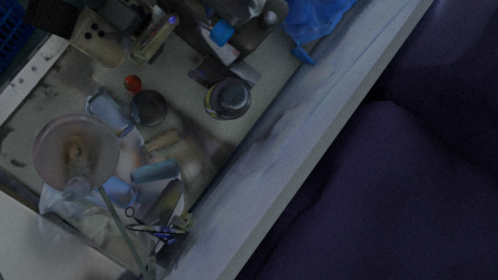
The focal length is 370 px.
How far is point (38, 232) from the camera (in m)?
0.84
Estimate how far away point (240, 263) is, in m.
0.61
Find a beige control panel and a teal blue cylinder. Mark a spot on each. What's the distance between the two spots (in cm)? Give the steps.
Beige control panel: pixel (152, 51), depth ≈ 71.6 cm
Teal blue cylinder: pixel (146, 171), depth ≈ 88.0 cm
Gap in the image plane ≈ 25.6 cm
Depth gap = 88.0 − 71.6 = 16.4 cm
Total distance = √(gap in the image plane² + depth gap²) = √(25.6² + 16.4²) = 30.4 cm
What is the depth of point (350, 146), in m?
0.64
